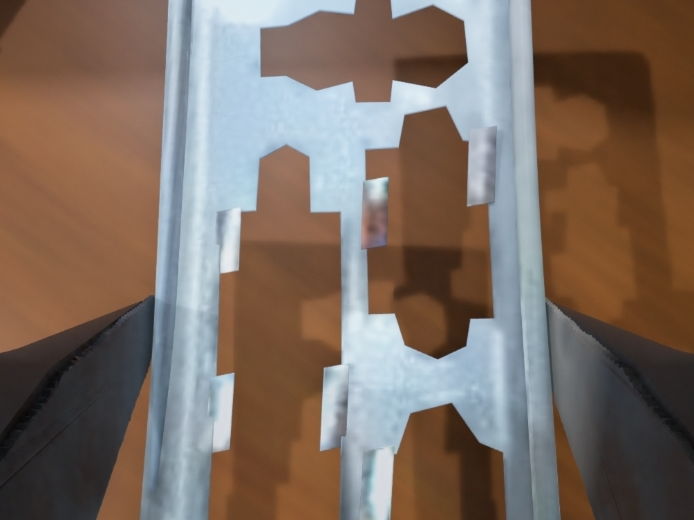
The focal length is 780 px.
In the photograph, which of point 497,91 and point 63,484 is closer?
point 63,484

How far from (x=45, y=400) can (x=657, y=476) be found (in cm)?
5.0

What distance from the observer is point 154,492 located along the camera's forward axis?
0.310ft

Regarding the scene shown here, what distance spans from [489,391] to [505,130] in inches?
1.35

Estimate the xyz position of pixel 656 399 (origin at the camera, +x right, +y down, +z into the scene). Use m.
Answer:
(0.025, 0.012, 0.064)

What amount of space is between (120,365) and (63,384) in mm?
18

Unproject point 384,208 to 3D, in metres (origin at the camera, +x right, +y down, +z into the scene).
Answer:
(0.005, -0.007, 0.101)

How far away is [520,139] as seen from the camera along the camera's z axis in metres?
0.101

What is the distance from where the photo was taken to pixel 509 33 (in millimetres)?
107

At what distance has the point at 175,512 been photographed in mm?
94

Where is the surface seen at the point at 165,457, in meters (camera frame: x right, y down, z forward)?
(-0.022, 0.024, 0.096)

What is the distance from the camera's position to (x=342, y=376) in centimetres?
9.6

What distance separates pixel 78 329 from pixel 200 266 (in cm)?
2.3

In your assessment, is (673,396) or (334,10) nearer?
(673,396)

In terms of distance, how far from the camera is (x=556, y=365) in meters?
0.092

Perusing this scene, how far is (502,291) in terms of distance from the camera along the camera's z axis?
98mm

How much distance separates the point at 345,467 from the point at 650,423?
4.1cm

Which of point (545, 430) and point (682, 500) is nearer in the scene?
point (682, 500)

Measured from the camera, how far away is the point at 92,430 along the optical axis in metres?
0.076

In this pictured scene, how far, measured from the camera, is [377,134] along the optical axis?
0.105 metres
